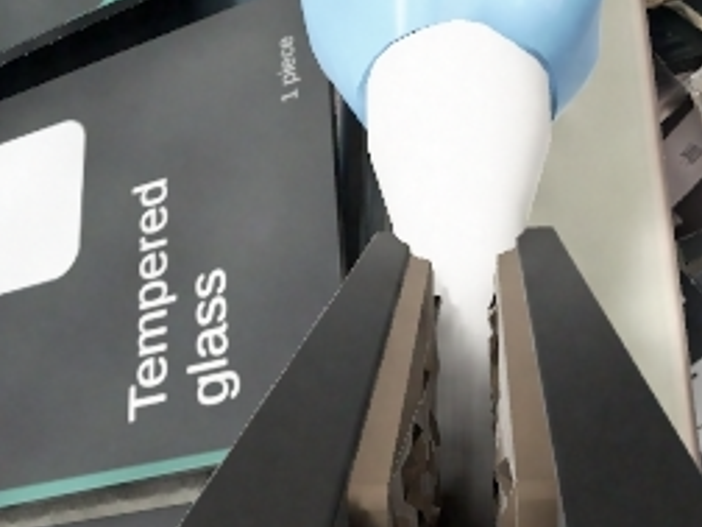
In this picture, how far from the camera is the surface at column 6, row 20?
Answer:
19.1cm.
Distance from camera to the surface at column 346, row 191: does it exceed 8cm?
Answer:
Yes.
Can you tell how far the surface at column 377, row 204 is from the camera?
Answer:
14.8cm.
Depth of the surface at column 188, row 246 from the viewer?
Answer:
15.4cm.
